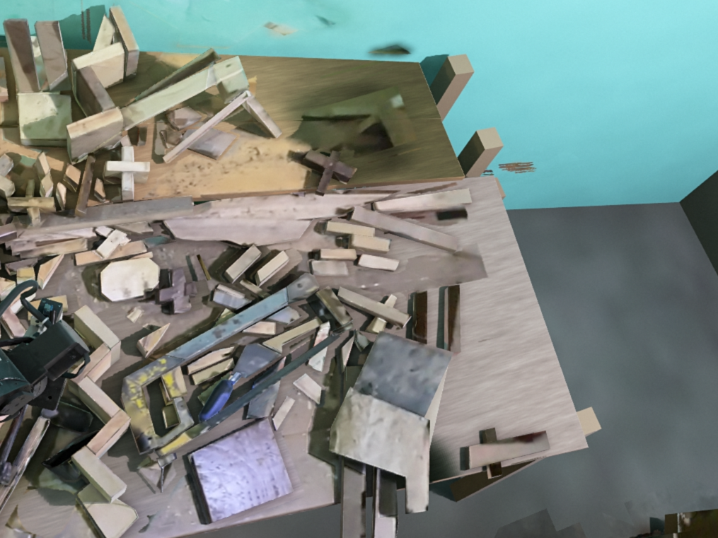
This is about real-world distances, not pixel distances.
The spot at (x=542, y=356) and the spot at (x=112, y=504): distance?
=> 2.7ft
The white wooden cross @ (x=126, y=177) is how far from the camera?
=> 5.0ft
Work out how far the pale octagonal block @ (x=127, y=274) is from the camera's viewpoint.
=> 5.1ft
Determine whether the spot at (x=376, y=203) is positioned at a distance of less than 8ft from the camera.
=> yes
